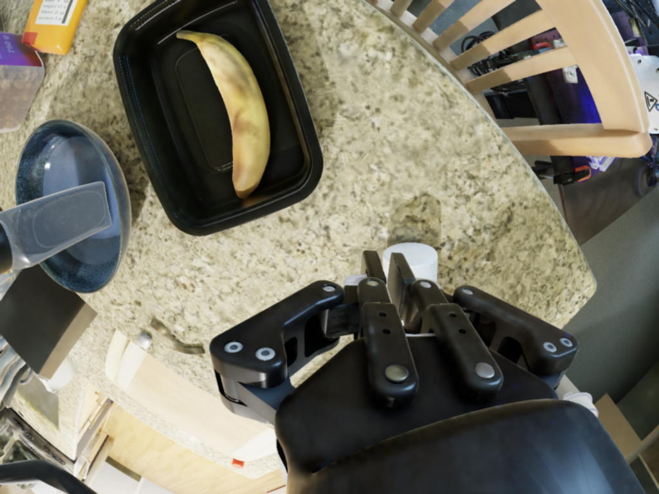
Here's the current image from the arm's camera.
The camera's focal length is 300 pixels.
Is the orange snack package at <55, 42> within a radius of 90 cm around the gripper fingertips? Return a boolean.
True
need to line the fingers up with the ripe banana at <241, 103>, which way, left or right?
left
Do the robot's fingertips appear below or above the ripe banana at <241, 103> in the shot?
Below
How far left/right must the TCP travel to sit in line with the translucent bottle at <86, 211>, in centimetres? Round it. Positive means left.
27
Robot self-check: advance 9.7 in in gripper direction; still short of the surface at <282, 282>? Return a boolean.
False
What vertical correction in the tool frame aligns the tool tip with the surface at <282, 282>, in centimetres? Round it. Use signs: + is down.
7
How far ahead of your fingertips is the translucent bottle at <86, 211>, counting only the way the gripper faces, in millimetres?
74
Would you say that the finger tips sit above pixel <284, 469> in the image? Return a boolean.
True
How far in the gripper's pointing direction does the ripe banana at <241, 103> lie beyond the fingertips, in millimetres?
86
